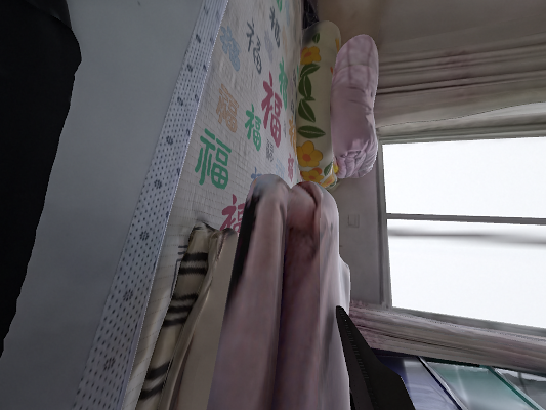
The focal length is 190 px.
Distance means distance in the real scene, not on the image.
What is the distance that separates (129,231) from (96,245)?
2.9cm

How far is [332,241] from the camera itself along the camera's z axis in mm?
121

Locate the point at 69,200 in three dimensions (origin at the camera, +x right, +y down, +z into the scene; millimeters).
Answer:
(-148, -4, 151)

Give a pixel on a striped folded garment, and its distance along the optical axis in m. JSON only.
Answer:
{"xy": [161, 372], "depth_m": 0.233}

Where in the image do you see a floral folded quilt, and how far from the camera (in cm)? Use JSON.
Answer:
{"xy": [309, 83], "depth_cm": 97.3}

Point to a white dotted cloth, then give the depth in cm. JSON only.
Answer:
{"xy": [109, 368], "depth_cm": 17.8}

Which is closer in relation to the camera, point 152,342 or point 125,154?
point 125,154

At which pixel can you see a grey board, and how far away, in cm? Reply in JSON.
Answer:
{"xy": [145, 44], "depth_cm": 20.8}

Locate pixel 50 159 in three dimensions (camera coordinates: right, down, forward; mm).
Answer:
(-151, -32, 142)

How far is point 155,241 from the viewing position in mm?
220

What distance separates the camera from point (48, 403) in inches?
5.51

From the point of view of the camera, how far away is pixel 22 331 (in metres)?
0.13

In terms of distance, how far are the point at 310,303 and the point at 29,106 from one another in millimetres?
205

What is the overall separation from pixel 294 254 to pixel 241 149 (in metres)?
0.35

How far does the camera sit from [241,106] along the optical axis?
0.41 m

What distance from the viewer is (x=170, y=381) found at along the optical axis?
239mm

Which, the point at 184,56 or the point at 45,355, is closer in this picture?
the point at 45,355

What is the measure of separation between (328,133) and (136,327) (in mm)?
972

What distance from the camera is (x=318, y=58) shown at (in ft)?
3.32

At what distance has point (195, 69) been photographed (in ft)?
0.91

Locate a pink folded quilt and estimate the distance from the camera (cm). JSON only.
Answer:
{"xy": [363, 151], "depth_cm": 92.5}

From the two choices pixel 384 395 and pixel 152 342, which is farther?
pixel 152 342
